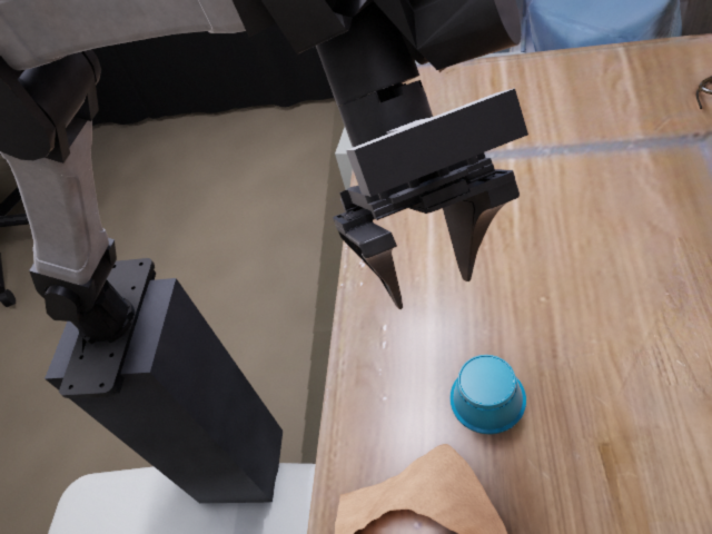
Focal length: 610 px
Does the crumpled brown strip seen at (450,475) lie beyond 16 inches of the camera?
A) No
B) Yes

B

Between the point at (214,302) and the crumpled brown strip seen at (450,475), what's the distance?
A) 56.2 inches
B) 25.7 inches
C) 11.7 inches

A

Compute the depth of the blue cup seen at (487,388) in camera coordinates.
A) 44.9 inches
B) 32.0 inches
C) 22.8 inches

C

